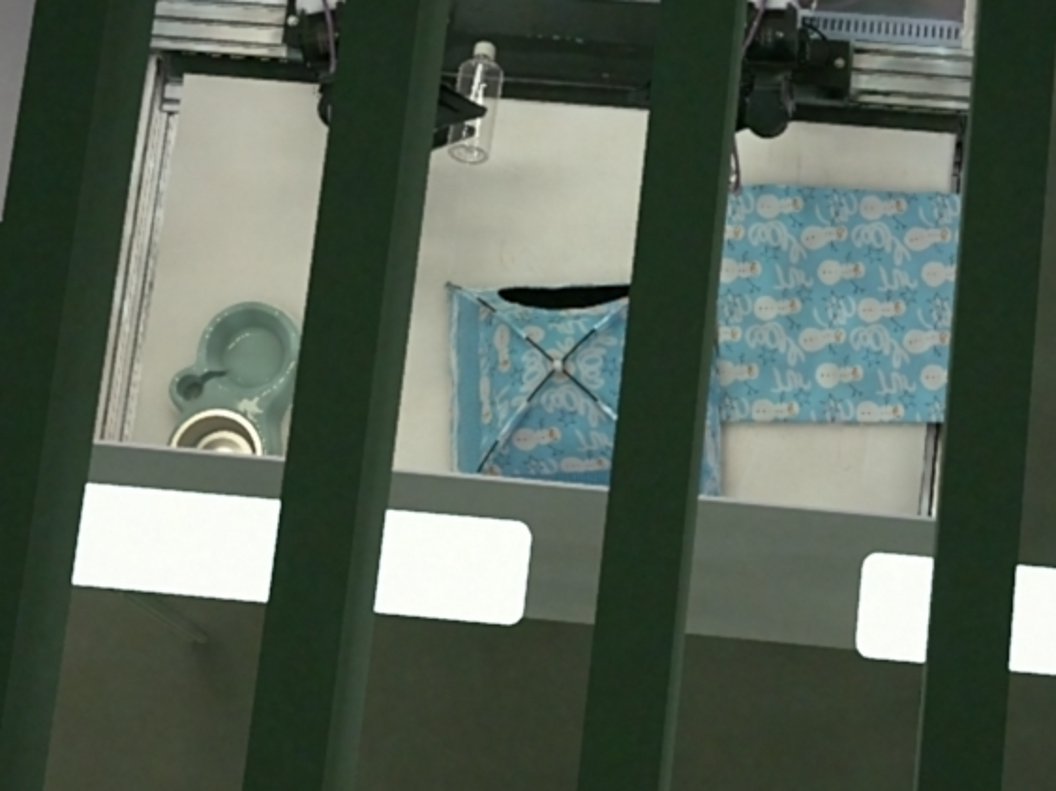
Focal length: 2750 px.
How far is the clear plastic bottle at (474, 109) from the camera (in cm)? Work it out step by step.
True size ≈ 15.1 cm
Opposite edges: (466, 162), (484, 54)
Apparent size = √((484 - 466)² + (162 - 54)²) = 109 px
Depth = focal length · true size / apparent size = 2750 · 15.1 / 109 = 381.0 cm
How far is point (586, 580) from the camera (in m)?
3.47
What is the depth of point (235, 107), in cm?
397.6
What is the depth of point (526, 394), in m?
3.60
